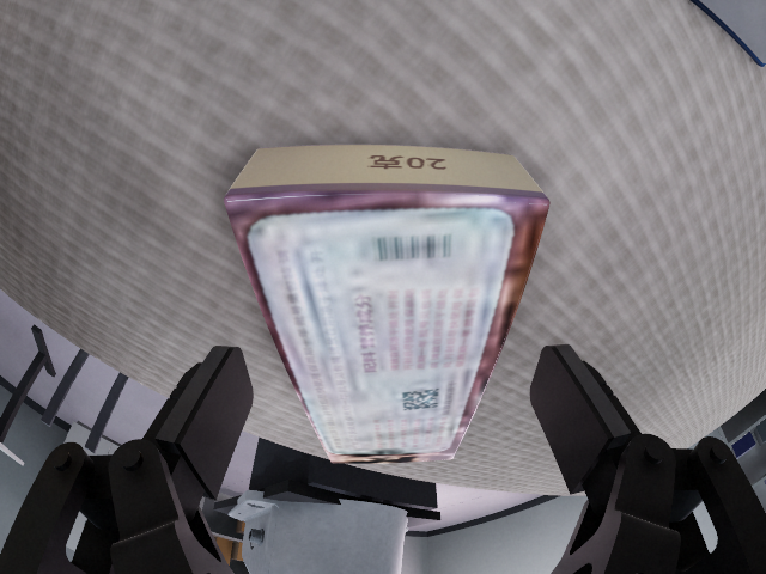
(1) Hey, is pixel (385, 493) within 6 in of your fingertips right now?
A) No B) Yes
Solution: A)
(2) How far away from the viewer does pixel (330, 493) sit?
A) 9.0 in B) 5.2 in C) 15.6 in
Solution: A)
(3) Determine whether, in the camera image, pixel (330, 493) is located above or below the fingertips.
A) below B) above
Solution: A)
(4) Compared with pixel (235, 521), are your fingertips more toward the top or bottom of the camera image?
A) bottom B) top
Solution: B)
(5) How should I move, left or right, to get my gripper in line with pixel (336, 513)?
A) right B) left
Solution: B)
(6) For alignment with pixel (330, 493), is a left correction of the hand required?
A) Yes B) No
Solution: A)
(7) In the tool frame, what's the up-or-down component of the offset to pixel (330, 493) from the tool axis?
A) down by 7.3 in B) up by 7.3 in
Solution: A)
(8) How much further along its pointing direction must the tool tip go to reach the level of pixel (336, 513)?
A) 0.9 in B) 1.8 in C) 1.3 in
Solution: B)
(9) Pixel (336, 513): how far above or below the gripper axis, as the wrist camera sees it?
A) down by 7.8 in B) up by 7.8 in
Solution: A)
